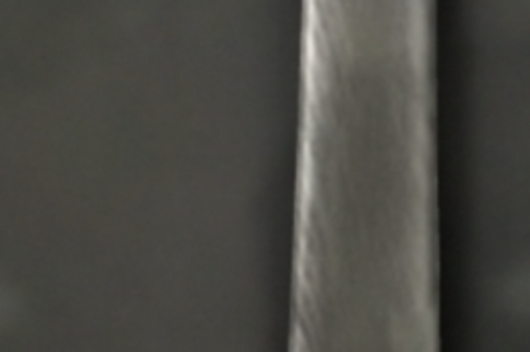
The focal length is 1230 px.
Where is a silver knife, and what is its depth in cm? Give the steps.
Position in the image: (343, 286)
Endpoints: (290, 323), (439, 323)
Apparent size = 439 - 290 = 149 px
Physical size ≈ 1.5 cm
Distance = focal length · physical size / apparent size = 1230 · 1.5 / 149 = 12.4 cm
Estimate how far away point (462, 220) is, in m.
0.12
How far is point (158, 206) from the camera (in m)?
0.12
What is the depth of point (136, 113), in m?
0.12
